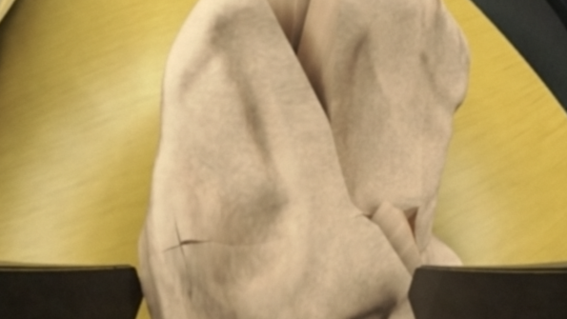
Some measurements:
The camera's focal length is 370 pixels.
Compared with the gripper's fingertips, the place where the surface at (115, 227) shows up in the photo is higher.
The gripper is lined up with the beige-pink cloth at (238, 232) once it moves 0.9 centimetres left and 1.4 centimetres up.
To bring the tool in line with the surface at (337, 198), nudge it right.
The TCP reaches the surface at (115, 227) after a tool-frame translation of 8.8 centimetres left, 4.9 centimetres down and 8.1 centimetres forward.
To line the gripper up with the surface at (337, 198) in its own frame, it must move 1.3 centimetres up.
